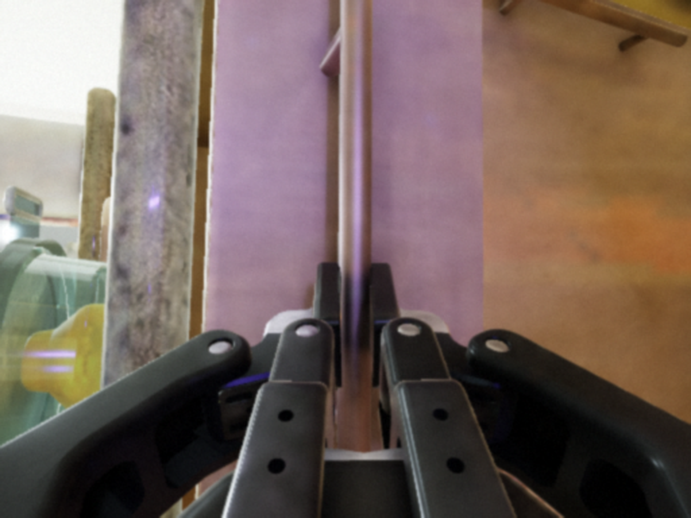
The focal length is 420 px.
**I want to know how far the point at (593, 350) is from the point at (647, 159).
A: 176 millimetres
B: 262 millimetres**
A

**How far into the scene is the point at (490, 74), counting from the camera?
A: 148 millimetres
B: 309 millimetres**
B

**Work out how far the point at (593, 350) is from the camera's viewpoint.
A: 331 millimetres
B: 162 millimetres**
A

